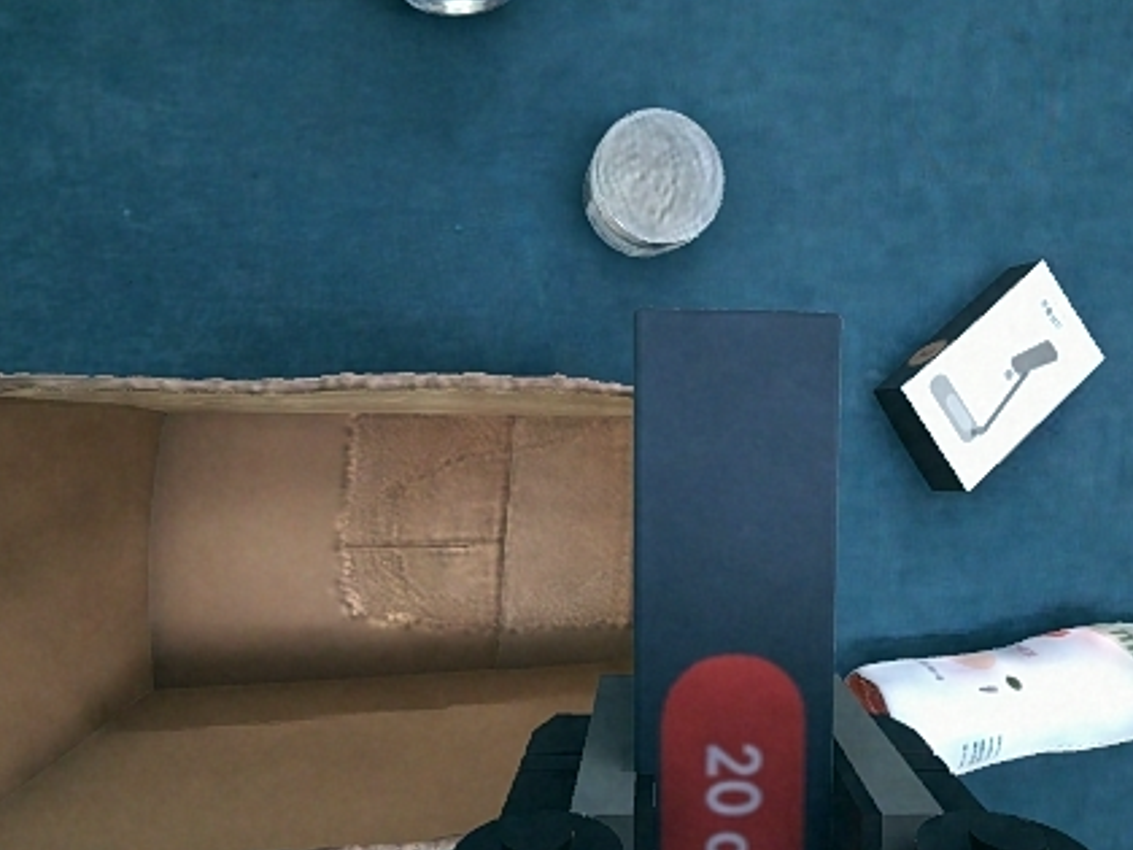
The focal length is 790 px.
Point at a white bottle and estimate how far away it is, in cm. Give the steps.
Pixel: (1093, 689)
Edges: (1018, 642), (1038, 752)
Span in pixels = sqrt((1038 - 1018)^2 + (752 - 642)^2) = 112 px
Physical span: about 5.6 cm
Distance = focal length * physical span / span in pixels = 790 * 5.6 / 112 = 39.5 cm
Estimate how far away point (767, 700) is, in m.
0.07
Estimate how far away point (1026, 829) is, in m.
0.06
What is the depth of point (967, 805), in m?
0.07
